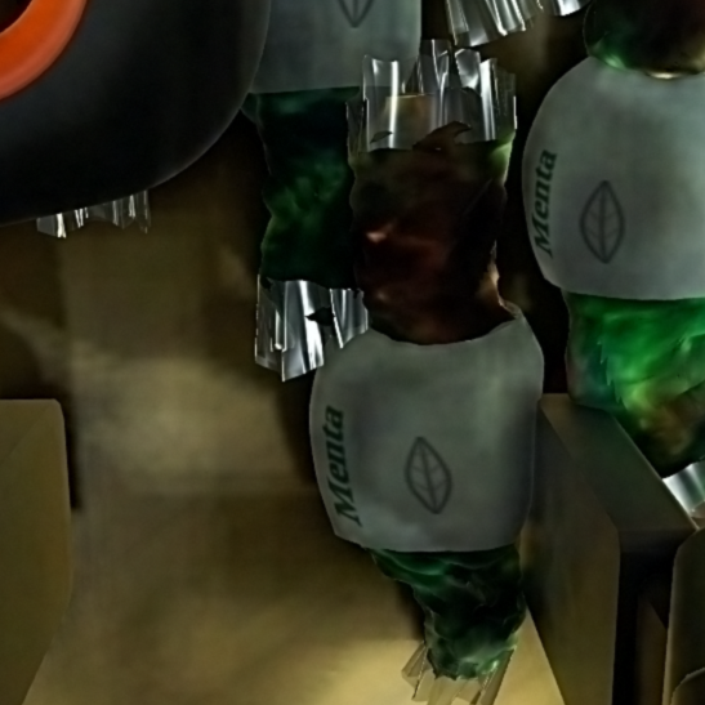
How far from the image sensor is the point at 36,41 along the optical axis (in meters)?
0.071

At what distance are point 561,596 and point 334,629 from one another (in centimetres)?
3.6

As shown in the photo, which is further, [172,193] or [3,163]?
[172,193]

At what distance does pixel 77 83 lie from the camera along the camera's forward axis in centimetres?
7.3

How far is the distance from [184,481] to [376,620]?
27 millimetres

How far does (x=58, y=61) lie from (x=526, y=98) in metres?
0.052

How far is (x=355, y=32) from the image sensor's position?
0.092m

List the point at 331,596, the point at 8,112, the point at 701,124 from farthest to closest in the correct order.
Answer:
1. the point at 331,596
2. the point at 701,124
3. the point at 8,112

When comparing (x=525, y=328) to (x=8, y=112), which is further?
(x=525, y=328)

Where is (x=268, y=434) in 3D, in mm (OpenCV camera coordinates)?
(-9, 9, 117)

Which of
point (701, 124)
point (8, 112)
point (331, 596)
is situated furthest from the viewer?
point (331, 596)

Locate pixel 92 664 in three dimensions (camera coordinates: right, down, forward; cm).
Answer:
(-3.0, 3.6, 12.3)

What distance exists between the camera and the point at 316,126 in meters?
0.096

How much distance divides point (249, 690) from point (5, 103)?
0.076 m

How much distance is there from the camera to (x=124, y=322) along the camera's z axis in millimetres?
114

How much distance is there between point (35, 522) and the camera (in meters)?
0.098

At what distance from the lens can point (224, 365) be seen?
0.115 metres

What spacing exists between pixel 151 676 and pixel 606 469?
63 millimetres

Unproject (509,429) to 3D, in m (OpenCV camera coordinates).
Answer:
(0.015, 0.007, 0.103)

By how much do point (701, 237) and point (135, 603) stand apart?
0.071 m

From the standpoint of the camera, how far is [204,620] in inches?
4.78

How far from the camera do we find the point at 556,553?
96 mm
